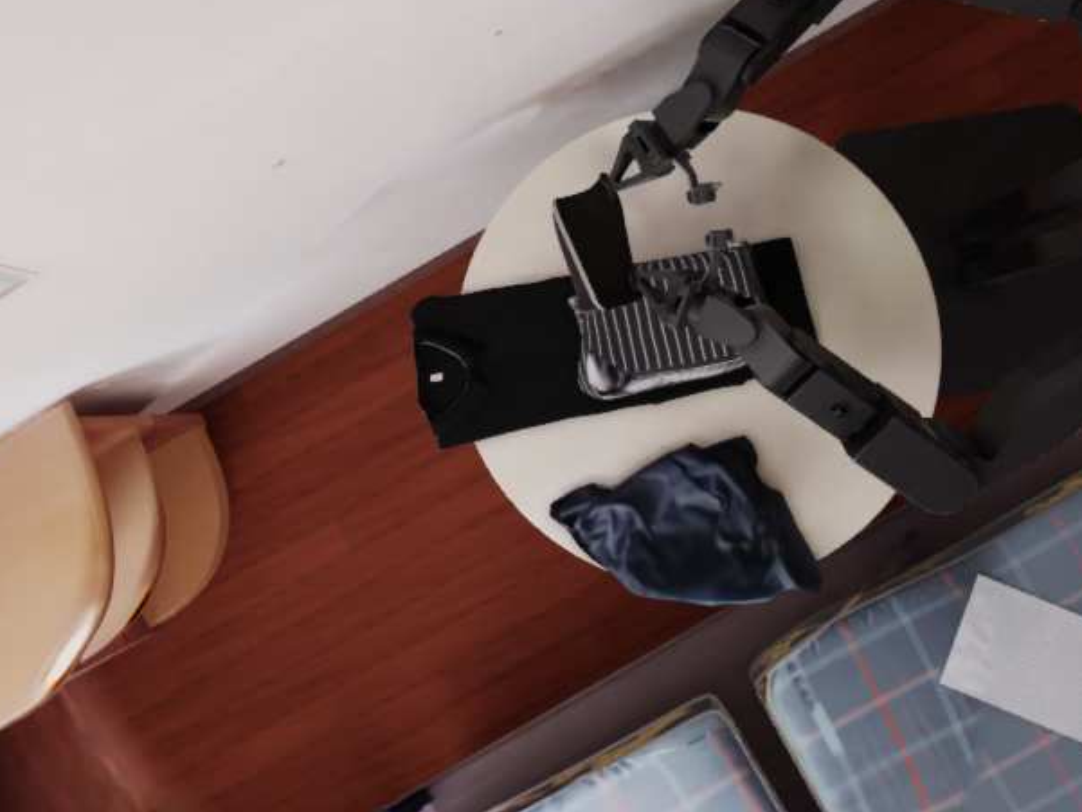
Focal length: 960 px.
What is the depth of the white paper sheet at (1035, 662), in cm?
172.3
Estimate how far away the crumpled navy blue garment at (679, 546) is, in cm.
157.8
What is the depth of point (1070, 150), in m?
2.097
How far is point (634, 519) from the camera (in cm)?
158.4
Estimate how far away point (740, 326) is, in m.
1.209
